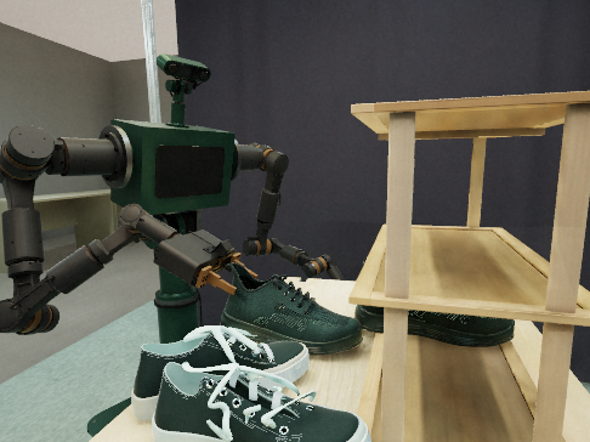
nearer item, the spot at column 322, row 134 vs the spot at column 163, row 134:
the spot at column 163, row 134
the spot at column 136, row 404 z distance from camera:
462 millimetres
depth order the spot at column 395, row 383 vs the spot at column 579, row 111 - farther:
the spot at column 395, row 383
distance camera to the spot at column 135, row 346:
2349 millimetres
real distance the spot at column 136, row 404 to the spot at column 135, row 346:
2127 millimetres
3D dist the spot at column 395, row 383 to the spot at column 328, row 194:
1774 millimetres
point-to-point distance the spot at column 322, row 134–the spot at column 163, row 134:
1197 millimetres
the spot at column 328, row 194 camera distance:
2114 millimetres
